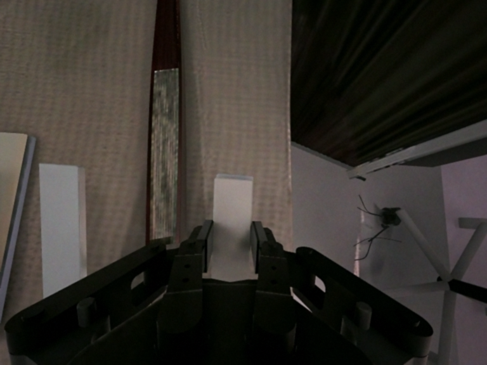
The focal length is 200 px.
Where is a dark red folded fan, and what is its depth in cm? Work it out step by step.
Location: (162, 213)
Endpoints: (148, 122), (185, 122)
Size in pixels = 185 - 148 = 37 px
True size: about 3.8 cm
Depth = focal length * true size / size in pixels = 200 * 3.8 / 37 = 20.5 cm
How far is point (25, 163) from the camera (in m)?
0.21
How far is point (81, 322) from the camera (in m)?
0.07
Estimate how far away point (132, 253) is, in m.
0.10
